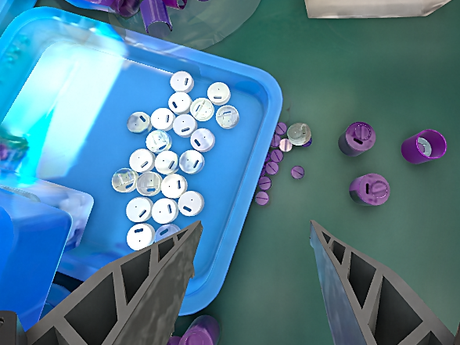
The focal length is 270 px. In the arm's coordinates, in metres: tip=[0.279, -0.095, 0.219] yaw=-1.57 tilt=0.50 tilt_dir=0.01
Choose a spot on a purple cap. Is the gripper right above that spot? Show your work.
Purple cap: at (412, 149)
Spot straight below the gripper: (265, 220)
Gap right in the picture ≈ 0.136 m
Gap up in the picture ≈ 0.065 m
Picture right, in the arm's axes = (cos(yaw), sin(yaw)) = (cos(-1.57), sin(-1.57)) = (0.001, -1.000)
Picture up, in the arm's axes = (-sin(yaw), cos(yaw)) = (1.000, 0.001)
Move = gap right × picture right + gap up × picture up = 0.136 × (0.001, -1.000) + 0.065 × (1.000, 0.001) = (0.065, -0.136) m
New position = tip + move = (0.279, -0.095) + (0.065, -0.136) = (0.344, -0.231) m
Distance to move = √(0.065² + (-0.136)²) = 0.151 m
Lined up (within 0.02 m)? 0.151 ≥ 0.02, so no
